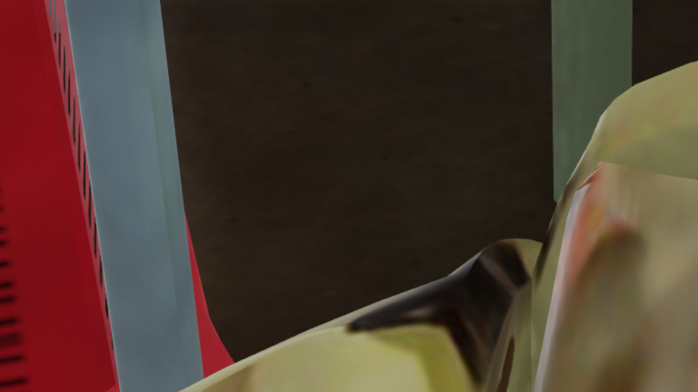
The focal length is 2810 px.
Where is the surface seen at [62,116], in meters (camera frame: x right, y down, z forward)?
(-0.108, -0.030, 1.059)

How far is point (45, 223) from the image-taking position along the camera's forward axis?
1.01m

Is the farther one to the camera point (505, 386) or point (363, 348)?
point (505, 386)

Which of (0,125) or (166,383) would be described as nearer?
(166,383)

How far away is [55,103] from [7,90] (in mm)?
23

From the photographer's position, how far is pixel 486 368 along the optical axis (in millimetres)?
552

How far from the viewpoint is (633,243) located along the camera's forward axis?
0.54 meters

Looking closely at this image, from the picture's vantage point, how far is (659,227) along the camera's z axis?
1.758 feet

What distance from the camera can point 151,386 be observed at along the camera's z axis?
30.79 inches

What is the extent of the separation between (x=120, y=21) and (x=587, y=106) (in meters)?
0.41

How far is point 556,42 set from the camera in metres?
1.08

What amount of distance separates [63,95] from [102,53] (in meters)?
0.35

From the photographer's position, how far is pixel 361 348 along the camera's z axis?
55.0 cm

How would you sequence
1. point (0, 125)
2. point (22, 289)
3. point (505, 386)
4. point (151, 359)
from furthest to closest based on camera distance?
point (0, 125)
point (22, 289)
point (151, 359)
point (505, 386)

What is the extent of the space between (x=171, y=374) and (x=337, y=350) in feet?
0.77

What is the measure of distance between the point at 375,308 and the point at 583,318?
4.9 cm

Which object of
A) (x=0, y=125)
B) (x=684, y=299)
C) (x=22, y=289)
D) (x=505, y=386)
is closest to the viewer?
(x=684, y=299)

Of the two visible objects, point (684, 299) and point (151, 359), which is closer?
point (684, 299)

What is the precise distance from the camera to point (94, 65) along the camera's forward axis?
716 millimetres

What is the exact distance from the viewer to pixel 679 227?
0.53 metres

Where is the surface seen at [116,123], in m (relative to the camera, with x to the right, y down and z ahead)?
(-0.060, -0.019, 0.726)

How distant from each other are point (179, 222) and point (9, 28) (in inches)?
14.78

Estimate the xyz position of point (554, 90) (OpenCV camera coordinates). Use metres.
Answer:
(0.081, -0.041, 1.100)
